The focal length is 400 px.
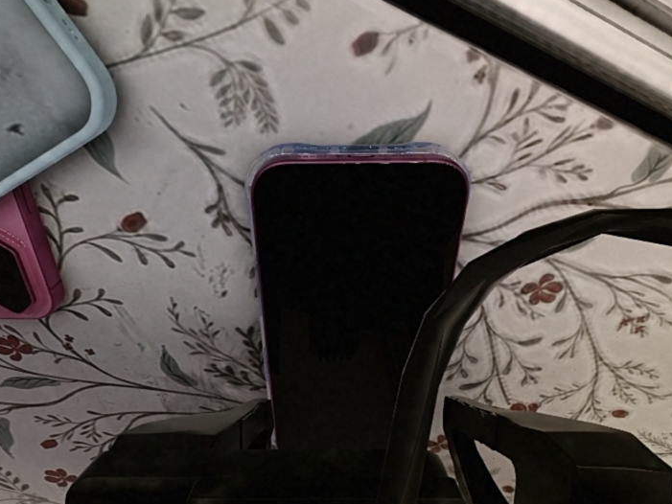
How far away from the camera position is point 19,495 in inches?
9.16

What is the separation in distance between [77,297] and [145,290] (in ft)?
0.10

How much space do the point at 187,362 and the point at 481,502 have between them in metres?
0.13

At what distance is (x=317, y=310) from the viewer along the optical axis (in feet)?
0.50

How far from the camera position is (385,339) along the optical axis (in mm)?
160

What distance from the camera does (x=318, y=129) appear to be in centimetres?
13.9

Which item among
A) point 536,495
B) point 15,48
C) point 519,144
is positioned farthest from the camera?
point 519,144

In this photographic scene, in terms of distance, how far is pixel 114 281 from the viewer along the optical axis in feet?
0.54

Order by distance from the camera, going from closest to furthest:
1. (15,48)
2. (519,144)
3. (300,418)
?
1. (15,48)
2. (519,144)
3. (300,418)

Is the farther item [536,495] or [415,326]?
[415,326]

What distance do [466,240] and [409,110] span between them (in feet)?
0.18

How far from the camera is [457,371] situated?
0.19 metres

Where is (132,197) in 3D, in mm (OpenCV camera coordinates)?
(-75, -20, 149)

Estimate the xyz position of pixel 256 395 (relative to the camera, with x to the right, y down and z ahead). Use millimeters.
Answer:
(-39, 71, 198)

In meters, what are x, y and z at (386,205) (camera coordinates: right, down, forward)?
(0.017, -0.015, 0.133)

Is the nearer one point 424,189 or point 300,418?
point 424,189

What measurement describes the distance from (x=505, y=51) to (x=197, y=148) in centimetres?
15.7

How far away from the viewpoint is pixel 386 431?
0.19 metres

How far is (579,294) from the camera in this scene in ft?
0.57

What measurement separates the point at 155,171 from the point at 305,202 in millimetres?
57

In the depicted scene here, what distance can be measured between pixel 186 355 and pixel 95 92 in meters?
0.12

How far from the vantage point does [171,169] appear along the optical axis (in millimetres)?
144
